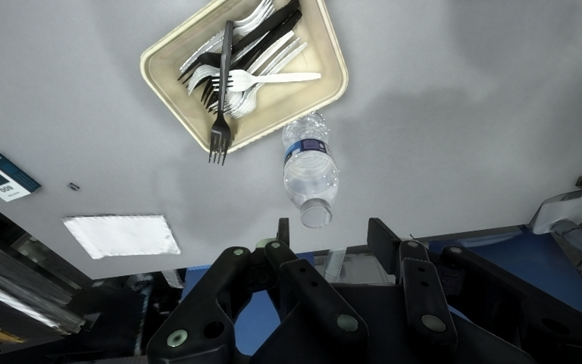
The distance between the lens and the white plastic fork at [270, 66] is 0.303 metres.
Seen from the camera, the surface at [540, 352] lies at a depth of 0.069 metres.
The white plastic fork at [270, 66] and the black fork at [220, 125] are 0.104 metres apart.
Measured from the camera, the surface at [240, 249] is 0.112 metres away.
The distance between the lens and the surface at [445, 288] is 0.113 metres.
